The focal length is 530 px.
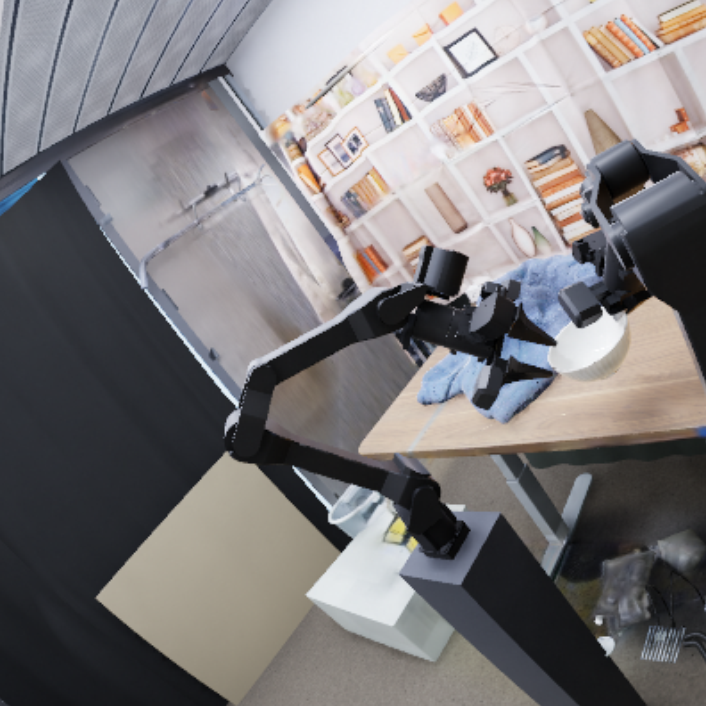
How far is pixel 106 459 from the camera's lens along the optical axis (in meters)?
1.980

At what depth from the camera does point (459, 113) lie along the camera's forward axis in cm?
127.2

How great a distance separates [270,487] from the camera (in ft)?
7.686

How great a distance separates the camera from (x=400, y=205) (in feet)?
5.207

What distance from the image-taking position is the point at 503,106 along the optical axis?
3.884 feet

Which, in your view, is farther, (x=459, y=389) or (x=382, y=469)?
(x=459, y=389)

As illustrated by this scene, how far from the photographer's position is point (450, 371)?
1251 millimetres

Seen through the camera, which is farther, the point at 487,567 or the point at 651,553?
the point at 651,553

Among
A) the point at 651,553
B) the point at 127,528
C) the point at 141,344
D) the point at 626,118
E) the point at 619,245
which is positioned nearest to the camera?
the point at 619,245

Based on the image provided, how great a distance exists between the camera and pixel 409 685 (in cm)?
158.2

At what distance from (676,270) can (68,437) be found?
2135 millimetres

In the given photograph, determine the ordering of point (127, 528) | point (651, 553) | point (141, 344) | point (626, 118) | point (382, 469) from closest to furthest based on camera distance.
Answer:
point (382, 469) → point (626, 118) → point (651, 553) → point (127, 528) → point (141, 344)

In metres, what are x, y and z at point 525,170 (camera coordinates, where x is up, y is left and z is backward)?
(0.475, -0.435, -1.254)

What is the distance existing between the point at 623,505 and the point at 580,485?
212 mm

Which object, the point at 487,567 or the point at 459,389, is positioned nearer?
the point at 487,567

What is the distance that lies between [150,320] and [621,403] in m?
1.944

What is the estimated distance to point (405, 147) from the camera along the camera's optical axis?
1.425 meters

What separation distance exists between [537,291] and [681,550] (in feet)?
3.078

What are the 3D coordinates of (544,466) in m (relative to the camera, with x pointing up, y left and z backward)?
(-0.481, -0.808, -2.096)

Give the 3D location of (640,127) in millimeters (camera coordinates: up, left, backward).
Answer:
(532, -655, -1018)

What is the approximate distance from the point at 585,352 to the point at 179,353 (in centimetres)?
184.9

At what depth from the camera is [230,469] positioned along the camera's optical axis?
7.386 ft

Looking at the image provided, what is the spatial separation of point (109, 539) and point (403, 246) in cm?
160.8
